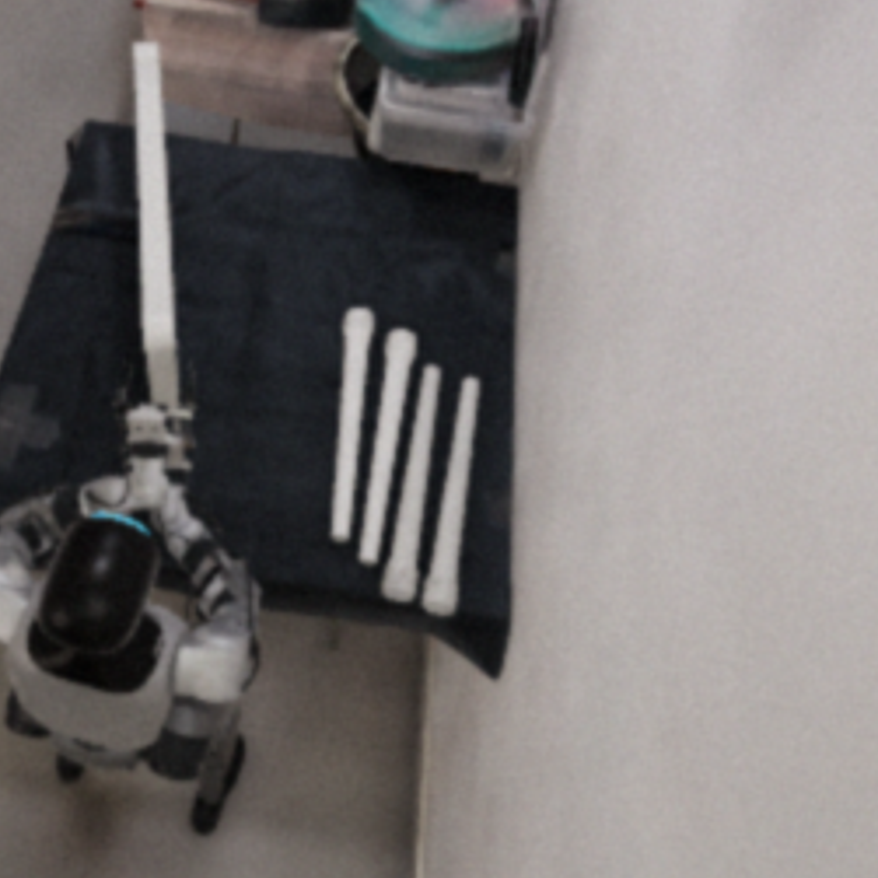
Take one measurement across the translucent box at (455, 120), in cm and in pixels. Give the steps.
True size ≈ 28.0 cm
Edges: (381, 119), (535, 123)
Size in pixels = √((535 - 381)² + (123 - 119)²) = 154 px
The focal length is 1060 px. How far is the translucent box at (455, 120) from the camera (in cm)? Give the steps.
Depth = focal length × true size / size in pixels = 1060 × 28.0 / 154 = 192.7 cm
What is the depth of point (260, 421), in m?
1.84
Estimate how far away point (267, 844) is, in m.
2.15
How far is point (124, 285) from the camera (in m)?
1.98
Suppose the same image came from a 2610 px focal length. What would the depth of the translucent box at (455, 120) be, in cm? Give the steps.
Depth = focal length × true size / size in pixels = 2610 × 28.0 / 154 = 474.5 cm
